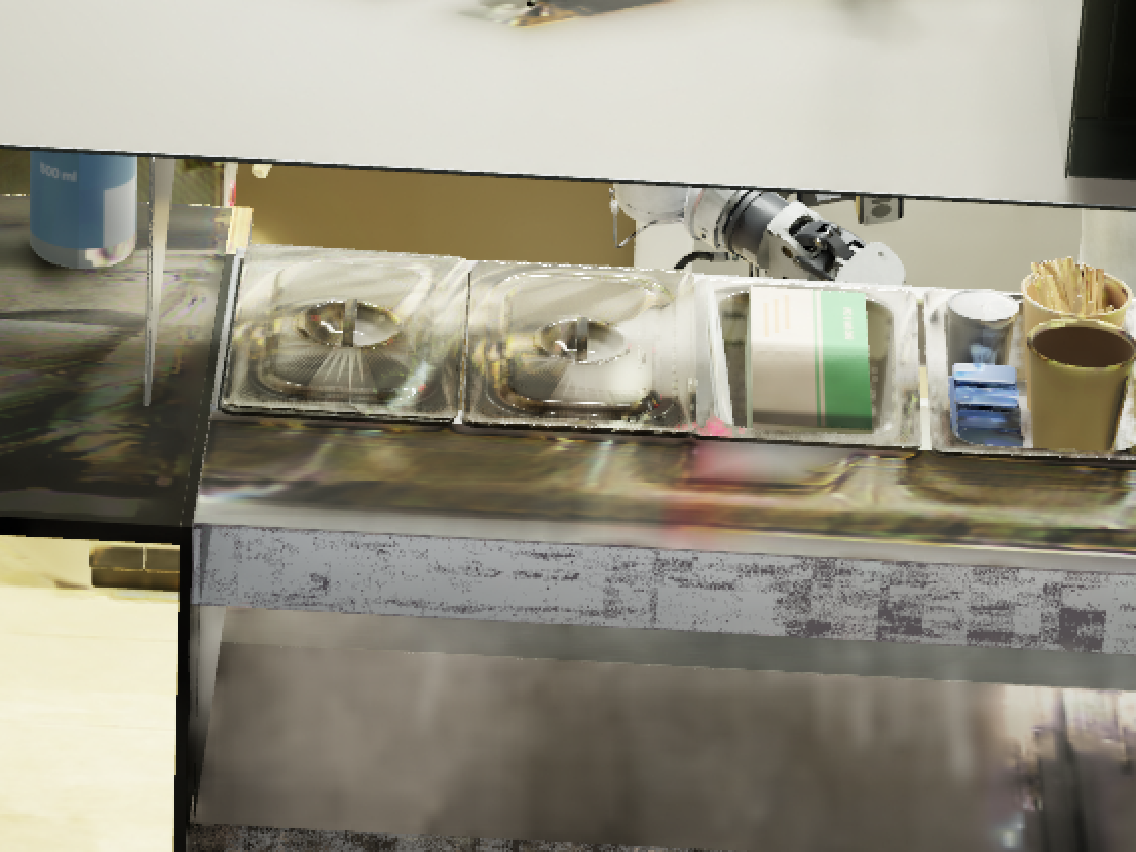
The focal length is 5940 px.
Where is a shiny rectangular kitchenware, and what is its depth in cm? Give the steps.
Position in the image: (529, 311)
Edge pixels: (468, 341), (695, 352)
Span in the image = sqrt((695 - 468)**2 + (352 - 341)**2) = 227 px
Physical span ~ 16.8 cm
Depth = focal length * physical span / span in the image = 5940 * 16.8 / 227 = 439.6 cm
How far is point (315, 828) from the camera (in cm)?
422.0
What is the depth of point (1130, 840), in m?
4.282
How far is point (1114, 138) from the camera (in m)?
3.987
